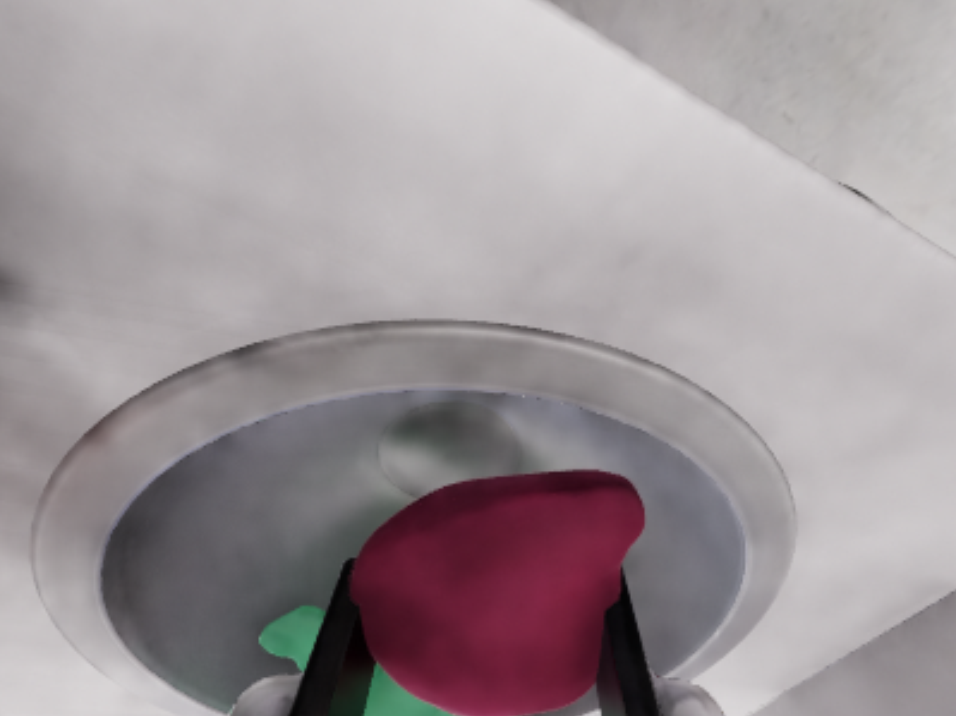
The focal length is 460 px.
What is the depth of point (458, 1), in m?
0.04
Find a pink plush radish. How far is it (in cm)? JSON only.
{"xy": [501, 583], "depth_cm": 8.7}
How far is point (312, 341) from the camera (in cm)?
6.2
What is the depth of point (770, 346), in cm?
7.0
